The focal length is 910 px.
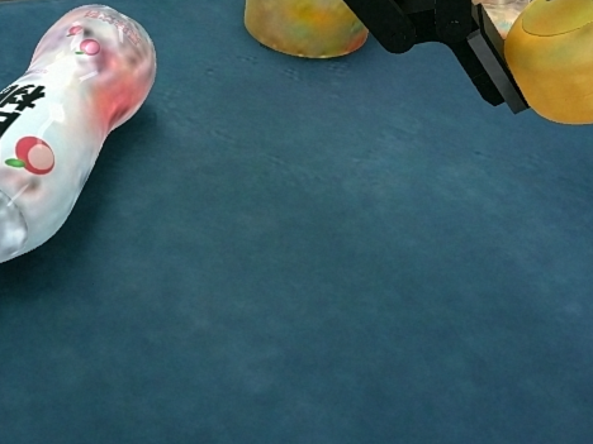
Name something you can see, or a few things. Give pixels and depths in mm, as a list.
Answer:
- bottle (20, 196): 400 mm

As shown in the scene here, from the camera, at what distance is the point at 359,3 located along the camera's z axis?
0.31 m

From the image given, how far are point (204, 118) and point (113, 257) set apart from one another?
0.446ft

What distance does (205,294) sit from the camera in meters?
0.44

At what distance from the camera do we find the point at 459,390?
41.8 cm

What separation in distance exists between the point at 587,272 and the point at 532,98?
0.20m

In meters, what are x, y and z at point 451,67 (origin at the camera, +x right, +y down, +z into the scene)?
(0.108, -0.108, 0.640)

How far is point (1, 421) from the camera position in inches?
14.56

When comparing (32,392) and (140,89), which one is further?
(140,89)

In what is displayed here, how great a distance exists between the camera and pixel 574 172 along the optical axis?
562 mm

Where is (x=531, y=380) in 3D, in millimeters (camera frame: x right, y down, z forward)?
(108, 73, 429)

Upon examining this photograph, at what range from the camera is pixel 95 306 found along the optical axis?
0.42 metres

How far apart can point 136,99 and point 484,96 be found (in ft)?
0.77

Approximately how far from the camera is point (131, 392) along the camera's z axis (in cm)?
39.0

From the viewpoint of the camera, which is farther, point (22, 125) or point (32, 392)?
point (22, 125)

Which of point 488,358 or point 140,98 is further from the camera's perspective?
point 140,98

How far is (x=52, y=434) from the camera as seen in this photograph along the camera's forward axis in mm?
369

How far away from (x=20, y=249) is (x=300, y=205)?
0.16 m
